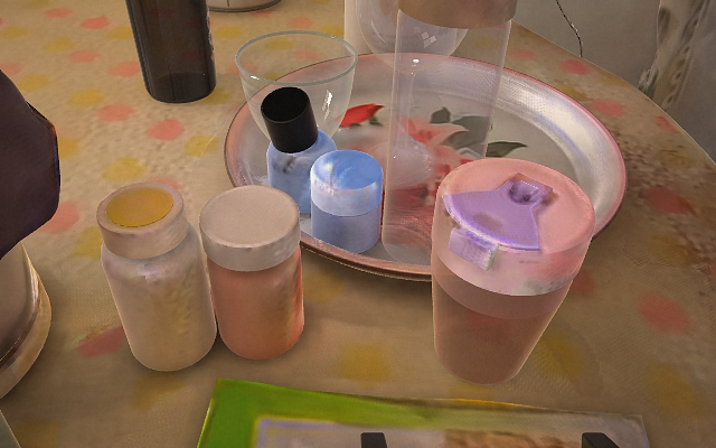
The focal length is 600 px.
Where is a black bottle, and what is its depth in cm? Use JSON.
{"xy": [186, 70], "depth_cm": 56.0}
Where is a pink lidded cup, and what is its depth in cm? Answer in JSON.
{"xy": [495, 353], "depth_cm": 32.0}
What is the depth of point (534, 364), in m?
0.363
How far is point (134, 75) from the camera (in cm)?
62.7
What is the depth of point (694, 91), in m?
0.865
